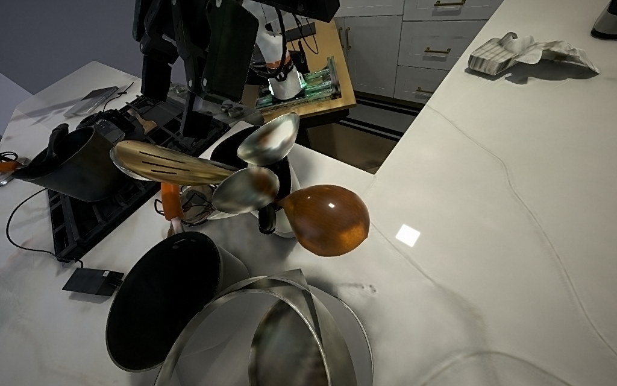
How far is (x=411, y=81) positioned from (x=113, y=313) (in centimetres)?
197.5

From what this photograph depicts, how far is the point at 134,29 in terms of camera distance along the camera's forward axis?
0.189m

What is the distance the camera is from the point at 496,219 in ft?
1.035

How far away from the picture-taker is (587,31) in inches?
19.37

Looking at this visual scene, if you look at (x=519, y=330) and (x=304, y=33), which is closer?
(x=519, y=330)

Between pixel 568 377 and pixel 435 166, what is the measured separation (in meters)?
0.313

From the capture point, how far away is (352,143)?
5.702 feet

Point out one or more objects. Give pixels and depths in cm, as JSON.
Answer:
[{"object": "brown ladle", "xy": [310, 215], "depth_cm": 18.0}, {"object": "stove grate", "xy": [78, 235], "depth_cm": 50.4}, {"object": "slotted turner", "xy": [162, 158], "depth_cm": 21.4}, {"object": "grey rectangular slab", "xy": [93, 104], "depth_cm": 115.5}, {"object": "striped cloth", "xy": [560, 48], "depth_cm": 40.2}, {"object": "serving spoon", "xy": [252, 189], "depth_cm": 18.0}]

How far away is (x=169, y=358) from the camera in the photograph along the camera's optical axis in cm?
12.5

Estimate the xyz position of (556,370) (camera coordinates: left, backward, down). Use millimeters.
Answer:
(-278, -219, 199)

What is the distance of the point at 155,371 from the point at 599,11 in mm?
1301

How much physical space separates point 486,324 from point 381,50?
1.828 m

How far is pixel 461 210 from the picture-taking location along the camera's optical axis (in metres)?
0.336

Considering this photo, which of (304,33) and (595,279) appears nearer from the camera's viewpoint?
(595,279)

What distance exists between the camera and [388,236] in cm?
34.3

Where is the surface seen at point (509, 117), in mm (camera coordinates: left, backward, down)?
(-424, -412, -158)

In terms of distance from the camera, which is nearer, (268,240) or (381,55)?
(268,240)

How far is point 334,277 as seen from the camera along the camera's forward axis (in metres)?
0.329
